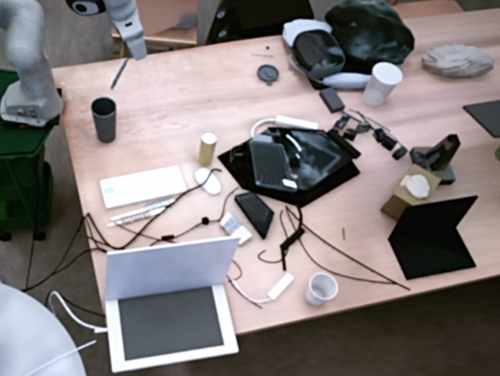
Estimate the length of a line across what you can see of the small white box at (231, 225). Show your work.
Real span ~ 10.8 cm
Opposite edges: (223, 217), (245, 241)
Span in the image = sqrt((245 - 223)**2 + (241 - 217)**2) = 33 px
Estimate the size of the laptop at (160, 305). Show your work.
Real span ~ 36.1 cm
Opposite edges: (106, 313), (226, 297)
Span in the image = sqrt((226 - 106)**2 + (313 - 297)**2) = 121 px
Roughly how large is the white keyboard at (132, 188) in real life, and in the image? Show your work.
Real span ~ 27.7 cm
Opposite edges: (102, 195), (182, 177)
Span in the image = sqrt((182 - 102)**2 + (195 - 177)**2) = 82 px
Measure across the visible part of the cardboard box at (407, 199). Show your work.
Real span ~ 19.0 cm
Opposite edges: (394, 219), (427, 171)
Span in the image = sqrt((427 - 394)**2 + (219 - 171)**2) = 58 px
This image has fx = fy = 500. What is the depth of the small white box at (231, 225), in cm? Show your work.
Distance = focal length * real span / span in the image = 500 * 10.8 / 33 = 163.6 cm
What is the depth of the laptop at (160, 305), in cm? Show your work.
Distance = focal length * real span / span in the image = 500 * 36.1 / 121 = 149.2 cm
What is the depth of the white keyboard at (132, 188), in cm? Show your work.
Distance = focal length * real span / span in the image = 500 * 27.7 / 82 = 168.9 cm
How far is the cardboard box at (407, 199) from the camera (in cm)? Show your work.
Distance = focal length * real span / span in the image = 500 * 19.0 / 58 = 163.8 cm
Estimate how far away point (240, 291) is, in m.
1.538
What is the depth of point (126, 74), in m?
1.956
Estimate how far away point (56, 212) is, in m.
2.474
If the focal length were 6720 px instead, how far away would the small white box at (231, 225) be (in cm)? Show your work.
Distance = focal length * real span / span in the image = 6720 * 10.8 / 33 = 2199.3 cm
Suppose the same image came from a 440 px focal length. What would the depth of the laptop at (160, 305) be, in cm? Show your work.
Distance = focal length * real span / span in the image = 440 * 36.1 / 121 = 131.3 cm
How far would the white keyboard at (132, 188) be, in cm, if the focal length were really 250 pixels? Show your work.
Distance = focal length * real span / span in the image = 250 * 27.7 / 82 = 84.5 cm
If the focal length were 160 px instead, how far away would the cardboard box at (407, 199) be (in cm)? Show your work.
Distance = focal length * real span / span in the image = 160 * 19.0 / 58 = 52.4 cm
